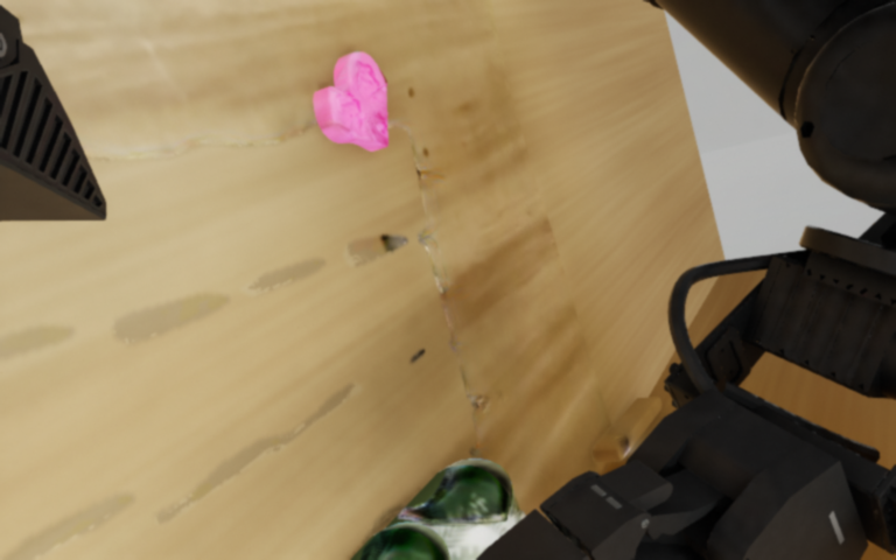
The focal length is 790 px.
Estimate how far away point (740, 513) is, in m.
0.256
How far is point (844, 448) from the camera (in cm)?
28.5
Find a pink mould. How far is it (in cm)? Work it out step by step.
Pixel: (361, 105)
Edge pixels: (349, 53), (351, 143)
Apparent size = sqrt((351 - 349)^2 + (143 - 53)^2) = 90 px
Physical size: about 5.3 cm
Distance from the camera = focal length * physical size / apparent size = 790 * 5.3 / 90 = 46.5 cm
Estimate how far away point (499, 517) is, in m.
0.444
